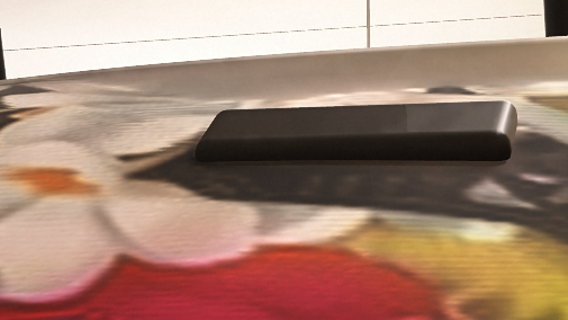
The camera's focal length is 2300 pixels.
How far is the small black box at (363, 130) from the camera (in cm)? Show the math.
Physical size ~ 10.9 cm
Opposite edges: (204, 131), (516, 130)
Size in the image = sqrt((516 - 204)**2 + (131 - 130)**2) = 312 px
Distance = focal length * physical size / size in the image = 2300 * 10.9 / 312 = 80.4 cm
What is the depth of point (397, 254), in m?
0.69
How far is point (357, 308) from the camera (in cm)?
65.0
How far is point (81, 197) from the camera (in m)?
0.77
